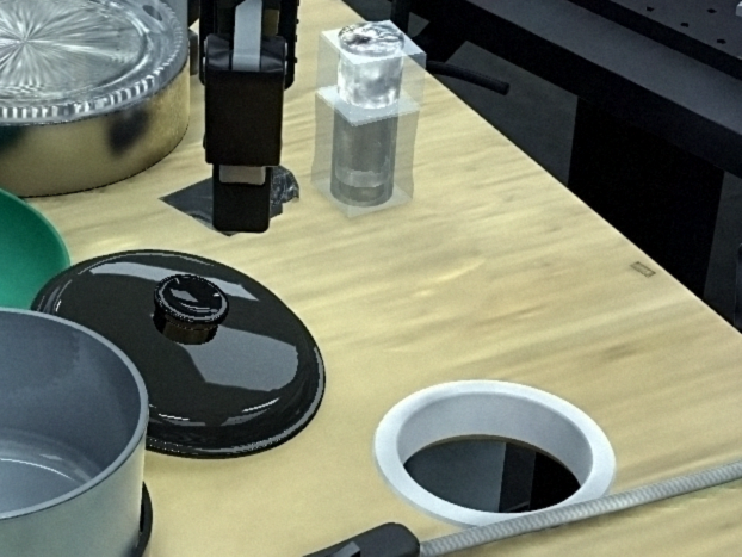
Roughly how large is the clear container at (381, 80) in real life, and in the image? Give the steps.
True size: about 8.9 cm
Edge pixels: (362, 214), (373, 21)
Apparent size = sqrt((373 - 362)^2 + (214 - 21)^2) = 193 px
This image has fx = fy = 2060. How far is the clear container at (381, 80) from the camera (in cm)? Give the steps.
Distance = focal length * true size / apparent size = 2060 * 8.9 / 193 = 95.0 cm
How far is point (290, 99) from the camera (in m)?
1.038
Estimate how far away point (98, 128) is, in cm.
93.9
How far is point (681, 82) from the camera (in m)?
1.138
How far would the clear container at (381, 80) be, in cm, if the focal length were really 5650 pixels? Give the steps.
Distance = focal length * true size / apparent size = 5650 * 8.9 / 193 = 260.5 cm
